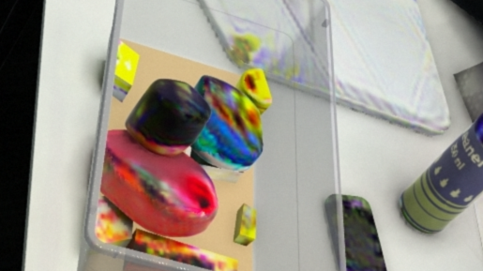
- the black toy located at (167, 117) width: 0.06 metres
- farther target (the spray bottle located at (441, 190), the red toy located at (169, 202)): the spray bottle
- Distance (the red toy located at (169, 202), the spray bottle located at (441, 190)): 0.28 metres
